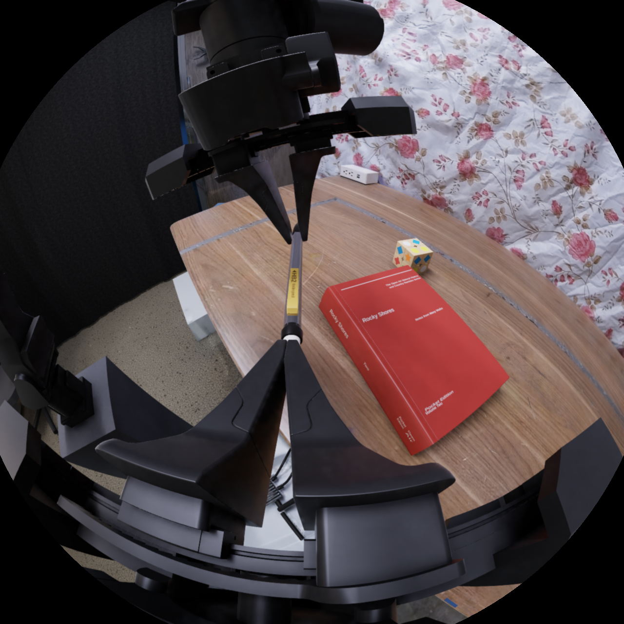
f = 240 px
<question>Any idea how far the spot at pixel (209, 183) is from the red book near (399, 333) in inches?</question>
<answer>72.4 inches</answer>
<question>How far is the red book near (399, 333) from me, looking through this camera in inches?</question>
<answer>10.7 inches</answer>
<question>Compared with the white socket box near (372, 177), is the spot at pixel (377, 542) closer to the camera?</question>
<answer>Yes</answer>
